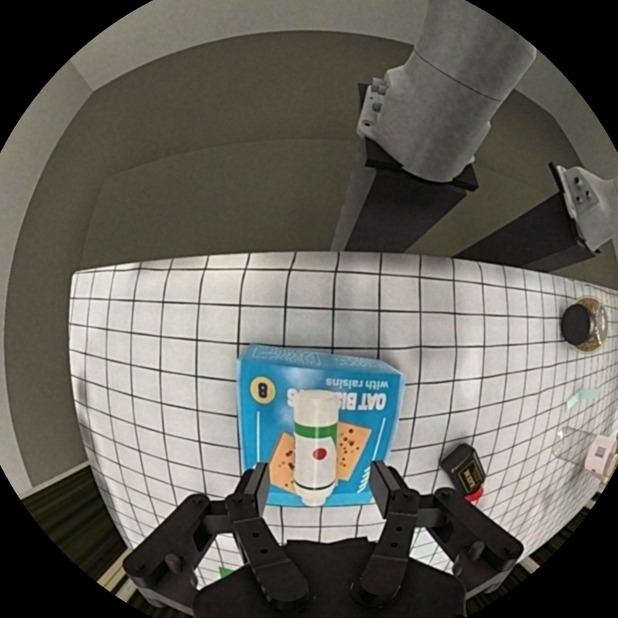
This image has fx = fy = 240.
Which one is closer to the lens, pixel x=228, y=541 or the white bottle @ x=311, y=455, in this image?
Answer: The white bottle @ x=311, y=455
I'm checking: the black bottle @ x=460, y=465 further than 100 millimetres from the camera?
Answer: Yes
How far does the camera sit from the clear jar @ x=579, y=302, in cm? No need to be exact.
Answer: ~21 centimetres
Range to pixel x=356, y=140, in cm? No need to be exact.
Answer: ~107 centimetres
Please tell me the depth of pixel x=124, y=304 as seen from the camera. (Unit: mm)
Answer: ~233 millimetres
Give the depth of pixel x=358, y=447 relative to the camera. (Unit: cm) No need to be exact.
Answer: ~18 centimetres
